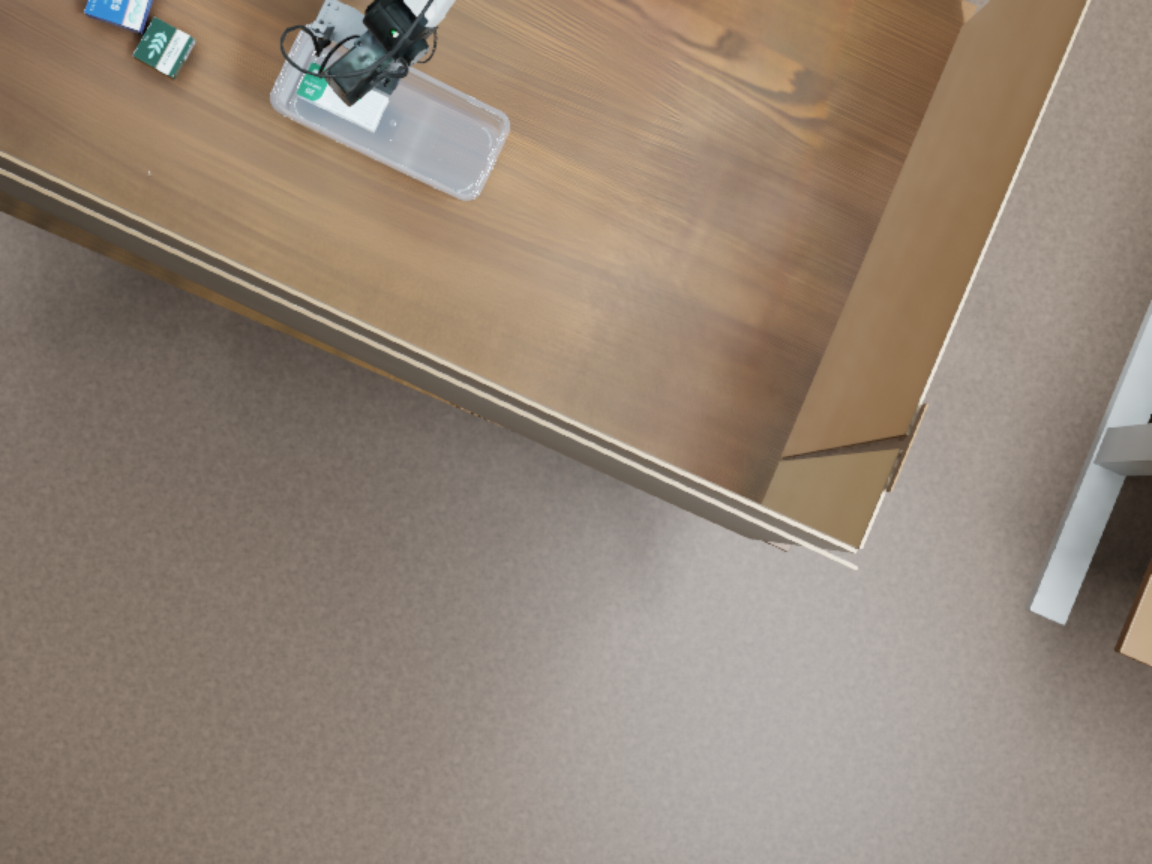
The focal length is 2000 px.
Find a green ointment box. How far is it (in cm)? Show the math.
Pixel: (162, 57)
Opposite edges: (142, 36), (185, 60)
Span in pixels = sqrt((185 - 142)**2 + (60 - 36)**2) = 49 px
Physical span ~ 6.8 cm
Depth = focal length * physical span / span in pixels = 2000 * 6.8 / 49 = 277.6 cm
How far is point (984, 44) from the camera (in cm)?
263.9
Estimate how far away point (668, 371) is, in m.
2.85
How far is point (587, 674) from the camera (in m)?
3.56
